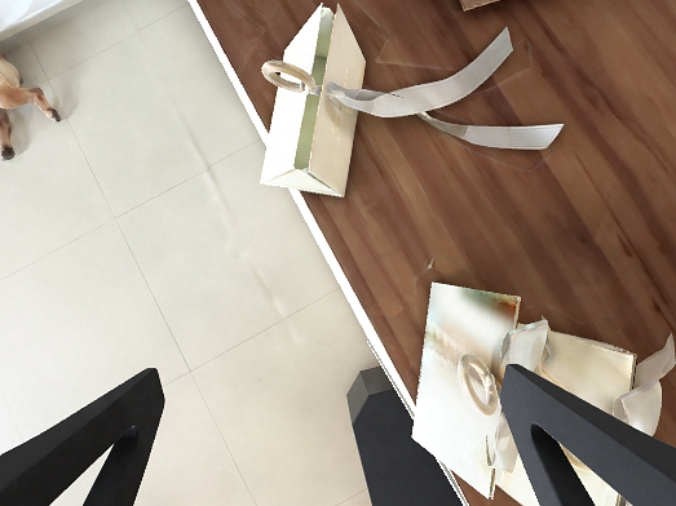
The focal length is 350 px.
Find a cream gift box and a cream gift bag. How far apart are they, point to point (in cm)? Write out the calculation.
Cream gift box: pixel (295, 138), depth ≈ 25.2 cm
Cream gift bag: pixel (477, 345), depth ≈ 25.0 cm
Gap in the image plane ≈ 19.7 cm
Depth gap = 25.2 - 25.0 = 0.2 cm
Total distance = √(gap in the image plane² + depth gap²) = √(19.7² + 0.2²) = 19.7 cm
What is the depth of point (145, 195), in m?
1.235
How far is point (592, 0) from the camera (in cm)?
32.3
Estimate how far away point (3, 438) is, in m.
1.165
